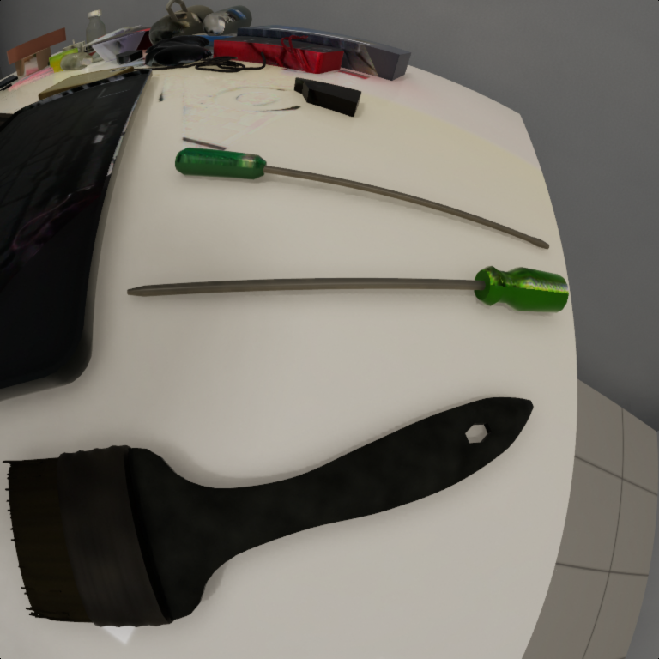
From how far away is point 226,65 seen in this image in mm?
310

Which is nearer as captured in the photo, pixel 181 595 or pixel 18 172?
pixel 181 595

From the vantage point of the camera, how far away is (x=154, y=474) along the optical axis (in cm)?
7.1

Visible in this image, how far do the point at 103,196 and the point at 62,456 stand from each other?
0.120m

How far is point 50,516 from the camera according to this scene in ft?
0.178

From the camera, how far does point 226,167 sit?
0.149 metres

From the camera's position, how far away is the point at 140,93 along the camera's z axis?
20.4 cm

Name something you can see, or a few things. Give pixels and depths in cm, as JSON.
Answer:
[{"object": "red black box", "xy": [238, 48], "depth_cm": 31.5}, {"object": "bright green-handled screwdriver", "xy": [551, 290], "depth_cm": 12.9}, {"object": "black paintbrush", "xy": [76, 557], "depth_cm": 5.0}, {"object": "long green-handled screwdriver", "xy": [241, 168], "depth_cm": 15.0}]

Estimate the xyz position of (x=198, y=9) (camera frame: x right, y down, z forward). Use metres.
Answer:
(-0.268, -0.657, 0.380)

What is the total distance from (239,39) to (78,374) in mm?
496

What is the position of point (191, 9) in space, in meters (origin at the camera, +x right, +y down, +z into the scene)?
(-0.279, -0.650, 0.371)

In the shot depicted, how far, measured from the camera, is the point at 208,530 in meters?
0.066

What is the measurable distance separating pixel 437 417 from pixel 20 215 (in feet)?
0.756

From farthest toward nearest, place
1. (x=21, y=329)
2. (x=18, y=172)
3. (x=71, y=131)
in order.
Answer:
(x=71, y=131) > (x=18, y=172) > (x=21, y=329)

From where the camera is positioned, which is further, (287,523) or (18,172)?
(18,172)

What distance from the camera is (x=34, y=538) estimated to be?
0.049 meters

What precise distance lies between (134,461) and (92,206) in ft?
0.424

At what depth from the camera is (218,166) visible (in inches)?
5.85
